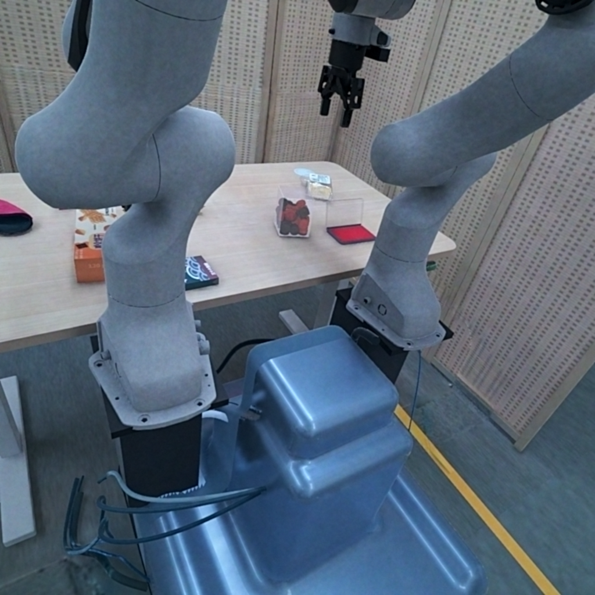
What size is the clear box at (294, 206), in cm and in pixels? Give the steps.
Real size ~ 13.1 cm
Edges: (291, 236), (297, 187)
Size in pixels = sqrt((297 - 291)**2 + (236 - 187)**2) = 49 px
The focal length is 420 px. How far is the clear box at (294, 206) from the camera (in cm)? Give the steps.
Distance from the camera = focal length * real size / size in pixels = 420 * 13.1 / 49 = 112.3 cm
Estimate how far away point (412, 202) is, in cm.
79.1
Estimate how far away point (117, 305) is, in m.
0.59
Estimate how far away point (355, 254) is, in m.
1.11
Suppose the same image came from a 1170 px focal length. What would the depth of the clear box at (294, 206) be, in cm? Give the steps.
Distance from the camera = focal length * real size / size in pixels = 1170 * 13.1 / 49 = 312.8 cm
